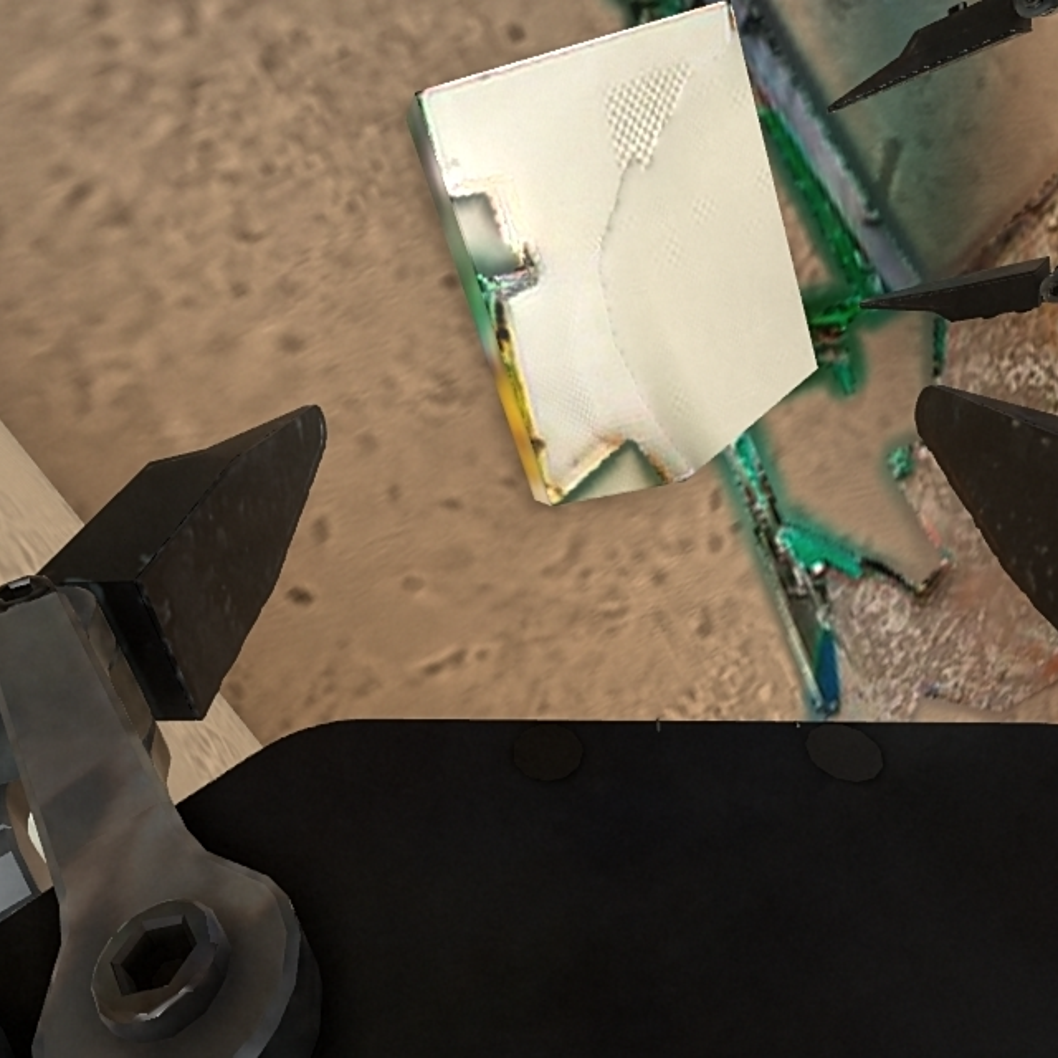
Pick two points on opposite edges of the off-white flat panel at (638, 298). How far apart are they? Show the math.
True span: about 16.7 cm
Opposite edges: (564, 48), (691, 476)
Span in pixels = sqrt((691 - 564)^2 + (476 - 48)^2) = 446 px
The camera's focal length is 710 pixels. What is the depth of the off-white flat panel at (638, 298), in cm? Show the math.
Depth = focal length * true span / span in pixels = 710 * 16.7 / 446 = 26.6 cm
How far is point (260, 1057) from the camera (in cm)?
2.9
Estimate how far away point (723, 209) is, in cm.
28.3
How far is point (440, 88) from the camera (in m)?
0.246
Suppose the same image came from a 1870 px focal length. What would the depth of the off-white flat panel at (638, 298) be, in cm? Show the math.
Depth = focal length * true span / span in pixels = 1870 * 16.7 / 446 = 70.0 cm
